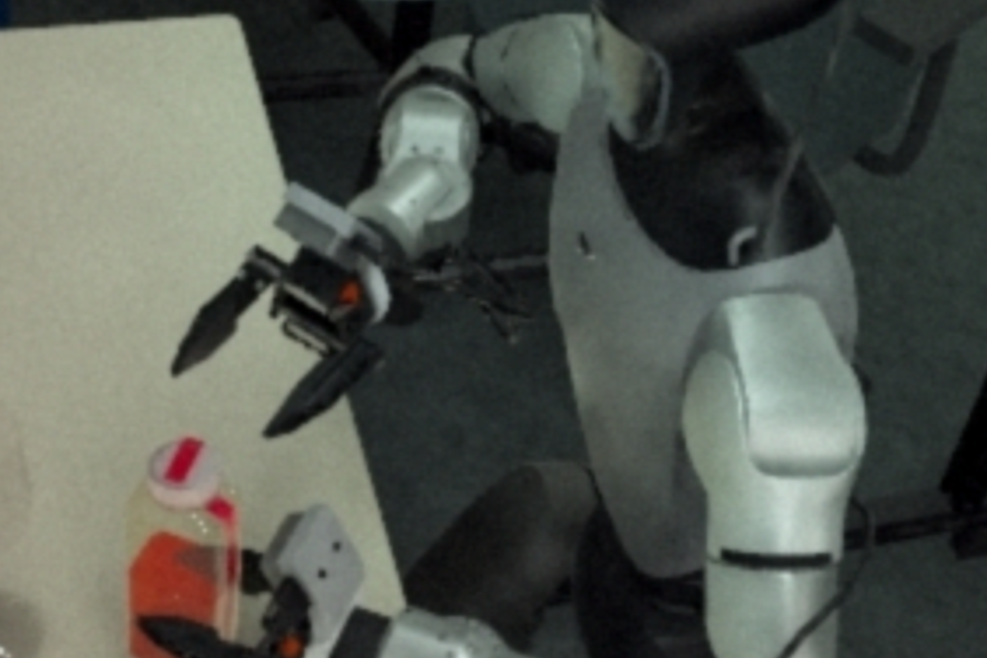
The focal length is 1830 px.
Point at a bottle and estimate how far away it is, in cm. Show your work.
Pixel: (187, 575)
Endpoints: (126, 579), (237, 579)
Span in pixels = 237 - 126 = 111 px
Actual span ≈ 6.1 cm
Depth = focal length · actual span / span in pixels = 1830 · 6.1 / 111 = 100.6 cm
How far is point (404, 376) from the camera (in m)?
2.298
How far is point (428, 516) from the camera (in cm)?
213.6
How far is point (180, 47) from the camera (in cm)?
150.9
